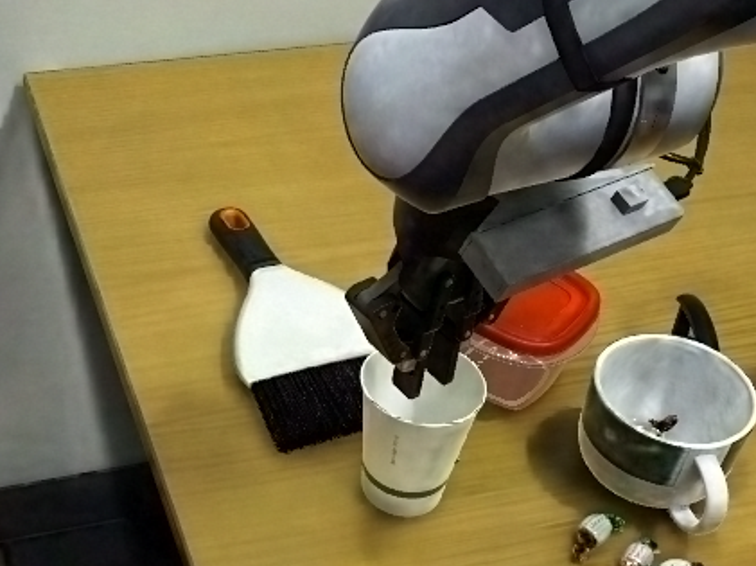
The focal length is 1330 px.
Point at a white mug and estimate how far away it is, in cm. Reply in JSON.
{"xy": [631, 369], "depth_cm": 103.3}
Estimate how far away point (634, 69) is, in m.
0.482
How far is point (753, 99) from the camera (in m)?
1.463
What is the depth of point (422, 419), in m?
1.000
